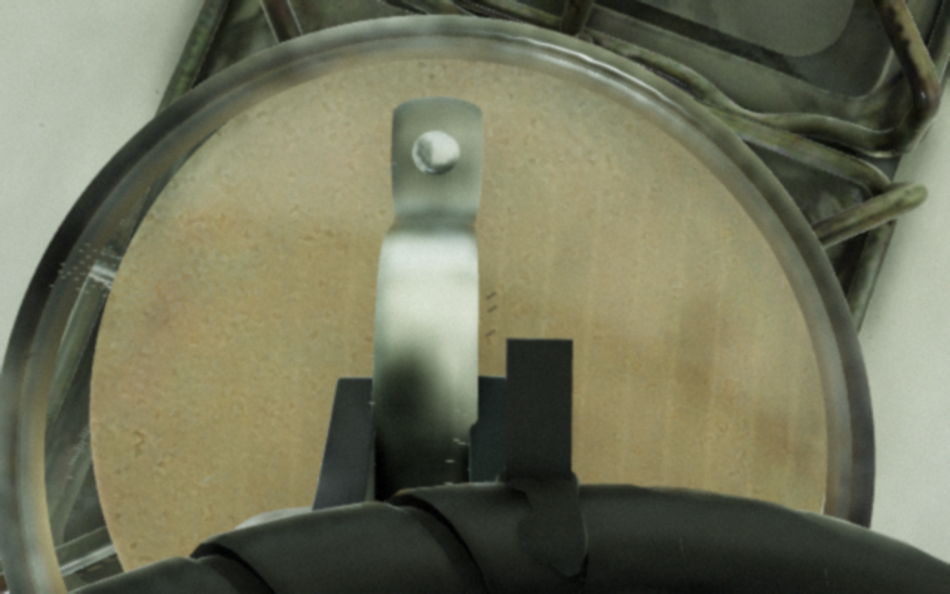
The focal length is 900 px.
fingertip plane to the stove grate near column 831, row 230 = 9.3 centimetres
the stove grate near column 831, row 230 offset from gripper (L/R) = right: 10.0 centimetres
